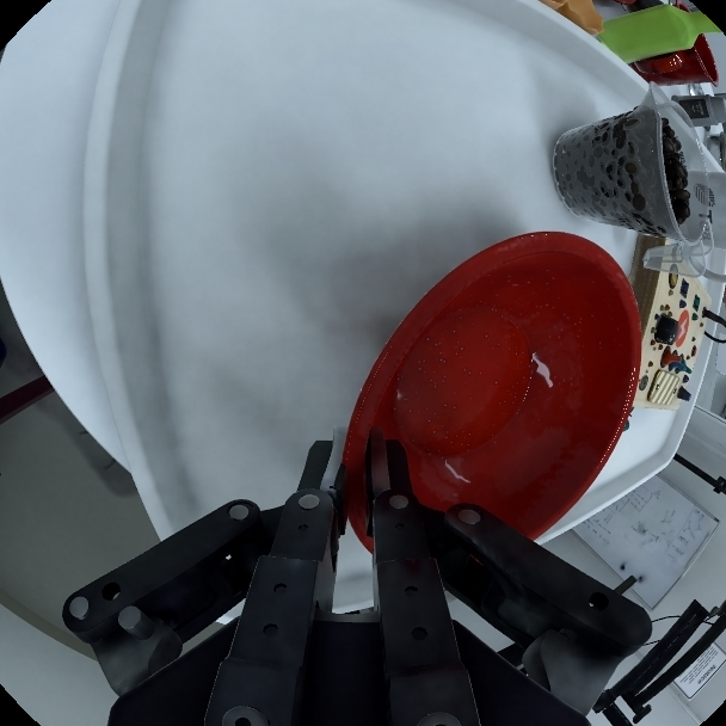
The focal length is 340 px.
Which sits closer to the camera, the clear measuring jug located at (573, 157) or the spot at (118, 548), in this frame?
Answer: The clear measuring jug located at (573, 157)
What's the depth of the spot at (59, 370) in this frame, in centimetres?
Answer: 13 centimetres
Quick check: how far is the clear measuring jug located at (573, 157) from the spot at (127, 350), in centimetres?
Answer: 26 centimetres
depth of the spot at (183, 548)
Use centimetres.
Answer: 6 centimetres
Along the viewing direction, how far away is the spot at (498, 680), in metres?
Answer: 0.03 metres
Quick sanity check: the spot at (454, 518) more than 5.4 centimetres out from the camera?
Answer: Yes
